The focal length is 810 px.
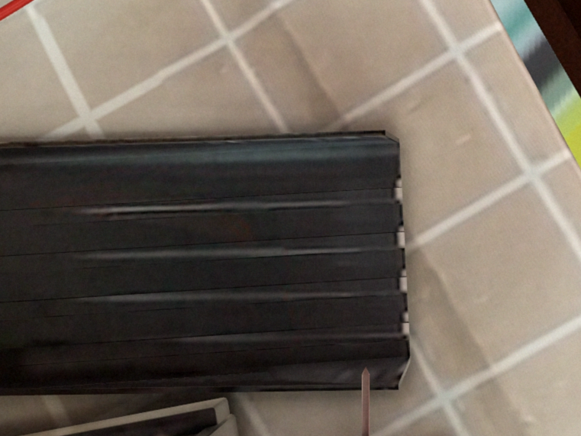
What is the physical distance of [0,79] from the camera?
0.231m

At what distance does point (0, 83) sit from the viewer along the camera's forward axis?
0.231m

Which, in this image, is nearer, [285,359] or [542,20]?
[285,359]

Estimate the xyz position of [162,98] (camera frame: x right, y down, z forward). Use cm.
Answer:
(-3.6, -3.3, 22.7)

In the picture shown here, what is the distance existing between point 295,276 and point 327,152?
34 mm

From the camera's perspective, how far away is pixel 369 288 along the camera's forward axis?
213mm

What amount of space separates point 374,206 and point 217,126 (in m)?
0.049

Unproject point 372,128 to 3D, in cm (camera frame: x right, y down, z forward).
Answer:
(2.2, -2.4, 22.1)

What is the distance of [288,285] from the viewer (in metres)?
0.215

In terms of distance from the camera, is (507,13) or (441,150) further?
(507,13)

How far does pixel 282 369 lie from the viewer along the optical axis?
8.36 inches

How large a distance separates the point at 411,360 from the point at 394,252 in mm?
29

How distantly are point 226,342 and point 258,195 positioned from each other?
40 mm

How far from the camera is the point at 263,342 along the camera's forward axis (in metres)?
0.215

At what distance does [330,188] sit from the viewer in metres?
0.218

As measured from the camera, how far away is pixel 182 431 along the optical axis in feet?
0.652
